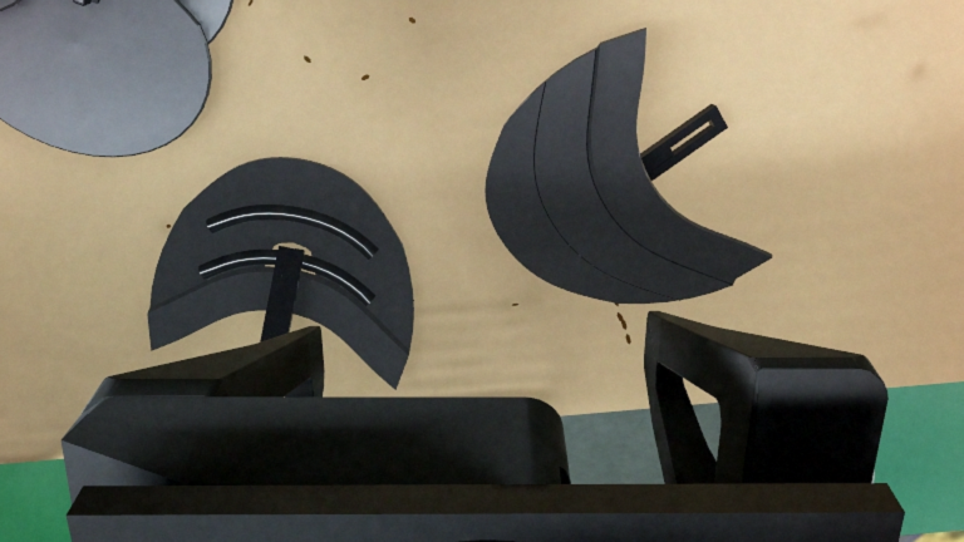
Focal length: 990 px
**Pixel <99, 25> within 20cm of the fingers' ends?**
Yes.

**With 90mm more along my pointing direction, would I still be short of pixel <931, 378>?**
No.

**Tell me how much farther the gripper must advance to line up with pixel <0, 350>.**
6.3cm.

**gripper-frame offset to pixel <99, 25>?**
Left 9.9cm / up 6.1cm / forward 6.0cm.

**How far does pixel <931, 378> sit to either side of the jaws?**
Right 13.6cm.

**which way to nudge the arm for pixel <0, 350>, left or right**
Left.

